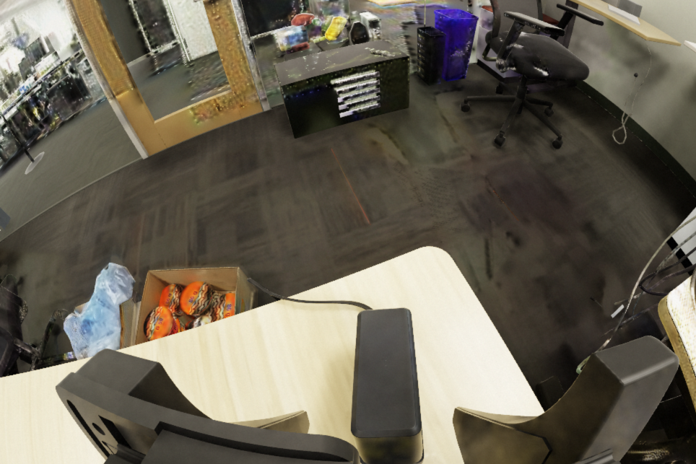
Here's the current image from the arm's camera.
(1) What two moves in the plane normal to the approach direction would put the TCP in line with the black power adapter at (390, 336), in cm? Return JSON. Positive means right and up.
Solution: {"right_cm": 0.5, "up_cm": 3.6}
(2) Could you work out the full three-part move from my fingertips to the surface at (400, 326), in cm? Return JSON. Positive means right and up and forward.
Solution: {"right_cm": 1.0, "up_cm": 3.9, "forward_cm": 3.0}
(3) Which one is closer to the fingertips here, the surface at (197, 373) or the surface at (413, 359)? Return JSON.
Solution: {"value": "surface at (413, 359)"}
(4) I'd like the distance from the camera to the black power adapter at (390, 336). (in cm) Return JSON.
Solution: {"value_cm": 14.8}
